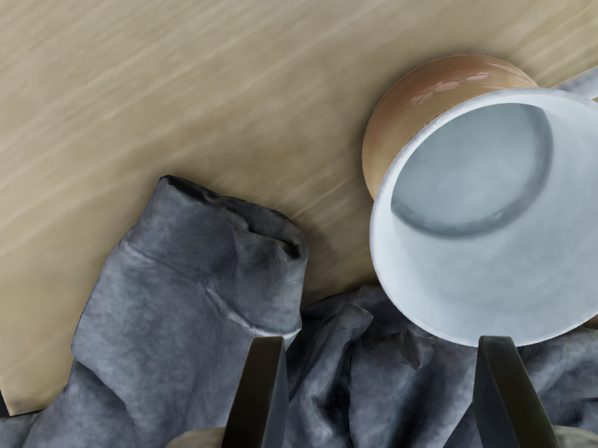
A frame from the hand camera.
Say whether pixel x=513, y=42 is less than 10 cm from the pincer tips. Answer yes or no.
No.
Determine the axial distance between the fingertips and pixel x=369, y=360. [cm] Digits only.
8.9
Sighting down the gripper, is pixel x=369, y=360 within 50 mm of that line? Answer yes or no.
No.
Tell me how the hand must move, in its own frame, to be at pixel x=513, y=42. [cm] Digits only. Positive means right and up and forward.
(6.5, 6.3, 14.2)
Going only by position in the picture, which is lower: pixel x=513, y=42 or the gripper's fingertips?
The gripper's fingertips.
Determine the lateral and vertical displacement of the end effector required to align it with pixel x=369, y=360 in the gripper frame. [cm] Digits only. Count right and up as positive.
(0.1, -7.1)
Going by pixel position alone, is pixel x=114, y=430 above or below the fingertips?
Below.
